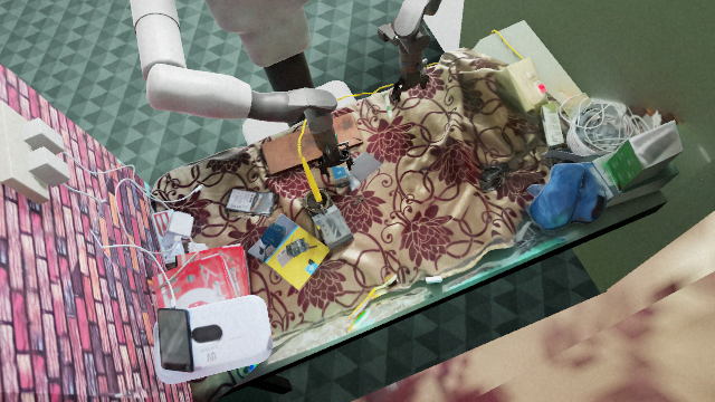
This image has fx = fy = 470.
[INFO] grip width for the black phone at pixel (171,347) (inches): 3
[INFO] viewer distance to the green box at pixel (657,147) (inches): 41
